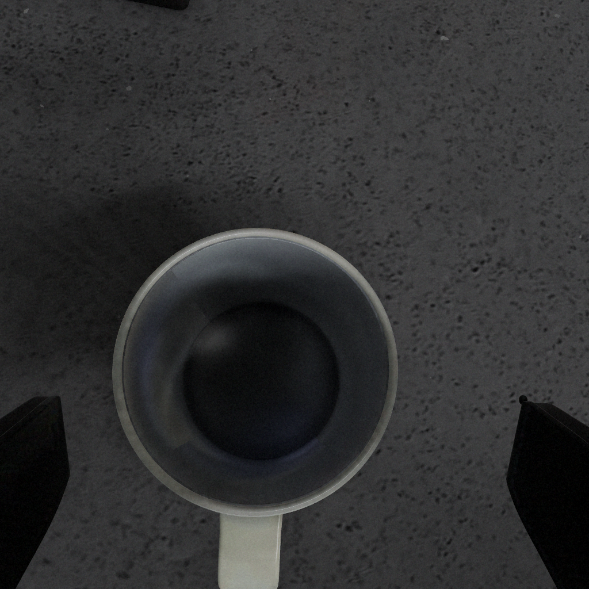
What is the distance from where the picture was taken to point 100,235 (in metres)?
0.257

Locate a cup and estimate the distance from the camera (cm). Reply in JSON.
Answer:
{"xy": [229, 420], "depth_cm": 23.8}

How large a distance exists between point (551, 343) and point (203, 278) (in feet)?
0.570

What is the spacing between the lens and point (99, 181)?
262 mm

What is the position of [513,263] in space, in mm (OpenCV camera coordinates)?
(108, -15, 264)

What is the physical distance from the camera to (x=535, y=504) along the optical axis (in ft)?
0.354

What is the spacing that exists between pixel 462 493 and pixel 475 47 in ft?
0.751

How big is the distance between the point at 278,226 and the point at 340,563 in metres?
0.156

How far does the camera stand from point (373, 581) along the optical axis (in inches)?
9.13

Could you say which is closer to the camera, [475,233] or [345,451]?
[345,451]

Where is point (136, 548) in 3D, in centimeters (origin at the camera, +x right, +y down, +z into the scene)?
(-6.8, 10.9, 23.0)

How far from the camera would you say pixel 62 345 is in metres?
0.246

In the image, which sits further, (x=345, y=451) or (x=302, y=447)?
(x=302, y=447)

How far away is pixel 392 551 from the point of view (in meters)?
0.235

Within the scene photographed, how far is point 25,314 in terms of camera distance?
0.813 feet

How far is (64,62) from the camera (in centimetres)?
27.4

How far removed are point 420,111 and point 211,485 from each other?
0.214 metres

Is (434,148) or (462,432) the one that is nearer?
(462,432)
